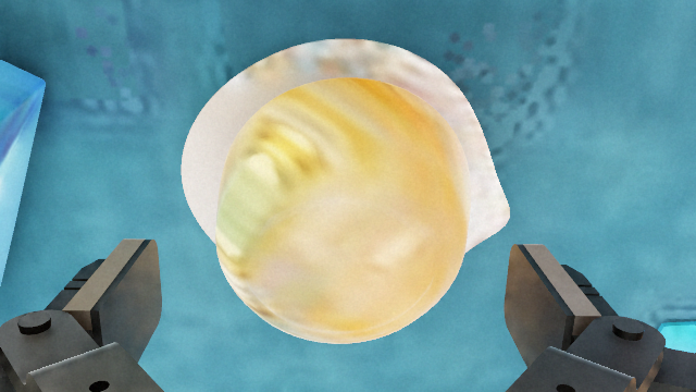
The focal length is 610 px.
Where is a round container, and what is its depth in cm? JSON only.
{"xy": [324, 225], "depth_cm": 14.8}
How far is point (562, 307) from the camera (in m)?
0.116
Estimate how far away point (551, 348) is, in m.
0.091
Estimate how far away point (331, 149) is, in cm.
14.6
